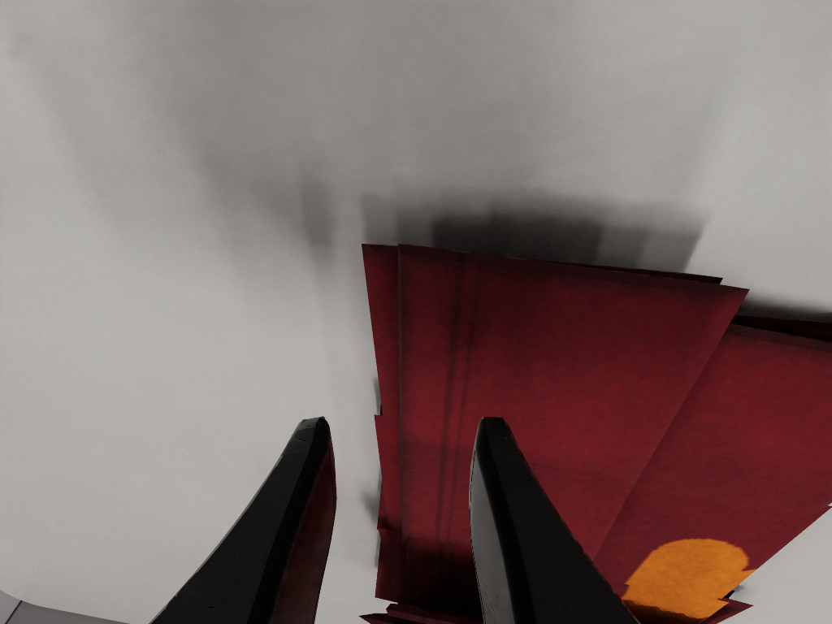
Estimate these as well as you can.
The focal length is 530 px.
Q1. Along the approach direction, how far must the gripper still advance to reach the spot at (595, 233)?
A: 4.4 centimetres
B: 9.2 centimetres
C: 39.3 centimetres
D: 19.0 centimetres
A1. A

Q2. can u tell if the spot at (595, 233) is left or right of gripper
A: right
B: left
A2. A

Q3. For alignment with the spot at (293, 205), would you move the gripper left or right?
A: left
B: right
A3. A

Q4. Determine the left-right offset of the spot at (814, 583) from the fingertips.
A: 17.6 centimetres right
B: 17.6 centimetres left
A4. A

Q5. How far forward is the spot at (814, 583), measured from the fingertips along where the gripper points?
A: 11.5 centimetres
B: 24.7 centimetres
C: 53.0 centimetres
D: 5.4 centimetres
A5. D

Q6. What is the forward (approach-axis) distance from the jaw tips to the spot at (293, 205)?
A: 5.7 centimetres
B: 3.6 centimetres
A6. A

